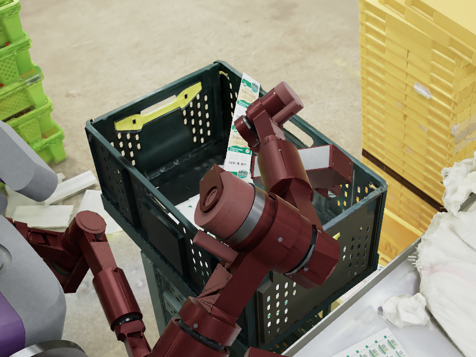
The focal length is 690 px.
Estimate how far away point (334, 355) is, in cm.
127.3
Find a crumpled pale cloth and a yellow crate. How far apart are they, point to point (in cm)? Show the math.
Crumpled pale cloth: at (418, 310), depth ≈ 132.9 cm
Yellow crate: at (380, 13), depth ≈ 198.9 cm
Offset in the image plane ≈ 74.0 cm
Depth offset = 198.9 − 132.9 = 66.0 cm
Distance = √(offset in the image plane² + depth offset²) = √(74.0² + 66.0²) = 99.2 cm
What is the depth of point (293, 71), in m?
3.20
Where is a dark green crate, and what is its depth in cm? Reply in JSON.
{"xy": [177, 173], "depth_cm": 186.8}
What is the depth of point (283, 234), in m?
0.72
